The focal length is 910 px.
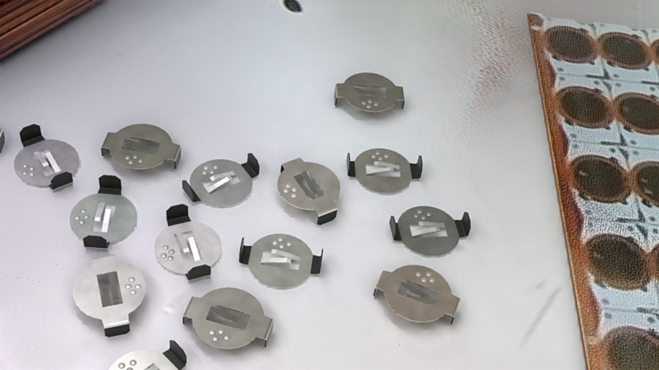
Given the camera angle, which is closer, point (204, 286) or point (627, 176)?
point (204, 286)

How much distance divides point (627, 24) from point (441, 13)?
66 mm

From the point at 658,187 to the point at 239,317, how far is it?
0.128 m

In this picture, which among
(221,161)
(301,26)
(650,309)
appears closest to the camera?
(650,309)

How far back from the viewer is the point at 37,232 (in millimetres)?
233

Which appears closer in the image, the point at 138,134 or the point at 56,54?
the point at 138,134

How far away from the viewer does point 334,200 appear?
0.245m

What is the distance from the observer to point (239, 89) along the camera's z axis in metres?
0.277

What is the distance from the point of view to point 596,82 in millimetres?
293

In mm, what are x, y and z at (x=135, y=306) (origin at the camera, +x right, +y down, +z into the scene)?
(-46, 29, 216)

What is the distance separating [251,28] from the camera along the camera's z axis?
0.297 m

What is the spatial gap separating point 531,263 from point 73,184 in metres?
0.125

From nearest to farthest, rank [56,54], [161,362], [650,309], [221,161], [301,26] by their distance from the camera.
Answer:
[161,362]
[650,309]
[221,161]
[56,54]
[301,26]

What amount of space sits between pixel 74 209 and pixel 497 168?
119 mm

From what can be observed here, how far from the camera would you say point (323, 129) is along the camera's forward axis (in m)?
0.269

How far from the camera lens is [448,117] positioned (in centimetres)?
27.8

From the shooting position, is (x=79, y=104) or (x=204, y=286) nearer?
(x=204, y=286)

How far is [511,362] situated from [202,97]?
0.391 ft

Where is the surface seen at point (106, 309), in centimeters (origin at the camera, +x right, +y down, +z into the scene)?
(-5.2, 2.9, 21.5)

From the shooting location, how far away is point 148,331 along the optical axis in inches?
8.55

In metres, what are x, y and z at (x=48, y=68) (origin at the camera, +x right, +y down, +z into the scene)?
(-0.085, -0.035, 0.274)

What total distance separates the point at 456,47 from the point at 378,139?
5.3cm

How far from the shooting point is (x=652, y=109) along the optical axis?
28.7 centimetres
